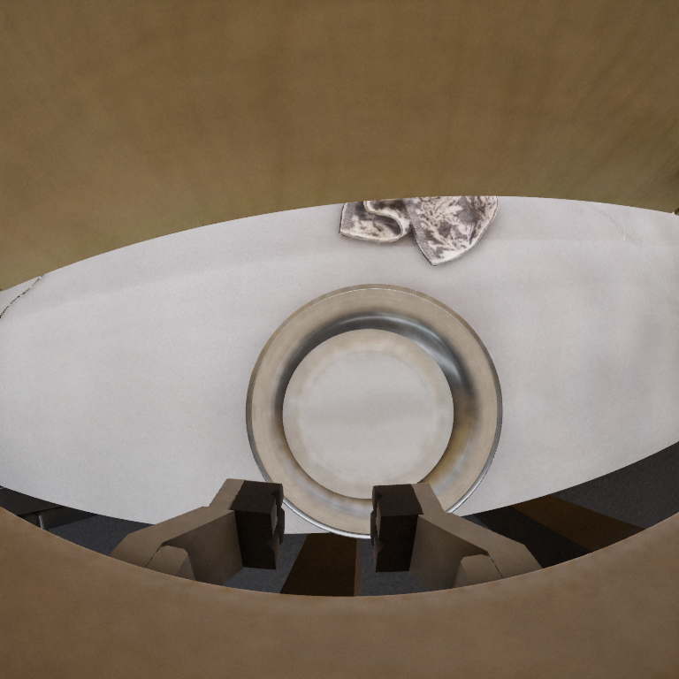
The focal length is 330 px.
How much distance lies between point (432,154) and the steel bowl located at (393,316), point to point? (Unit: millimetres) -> That's roughly 333mm.
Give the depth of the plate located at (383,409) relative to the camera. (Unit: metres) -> 0.405m or so.
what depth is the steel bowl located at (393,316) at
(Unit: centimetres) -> I'd say 43.5cm.
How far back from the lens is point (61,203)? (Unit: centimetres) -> Close to 9.6cm.
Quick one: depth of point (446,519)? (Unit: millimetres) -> Depth: 61mm.
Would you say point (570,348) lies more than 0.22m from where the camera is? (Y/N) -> Y.
